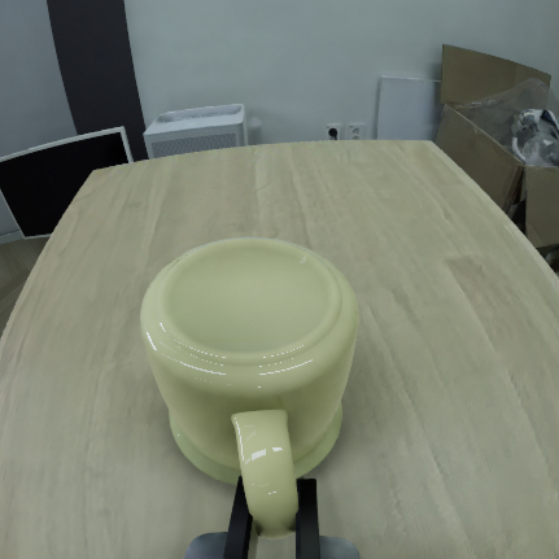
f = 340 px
lens-to-yellow cup @ (247, 393) distance:
3.7 in
depth reading for the spot at pixel (371, 142):
17.1 in
estimated depth of the spot at pixel (322, 547):
3.0 in
the spot at pixel (400, 553) to the spot at pixel (371, 142) dist:
18.2 in
point-to-point distance the yellow cup @ (247, 393)–the spot at pixel (384, 152):
15.9 in
the spot at pixel (161, 352) observed depth:
4.0 in
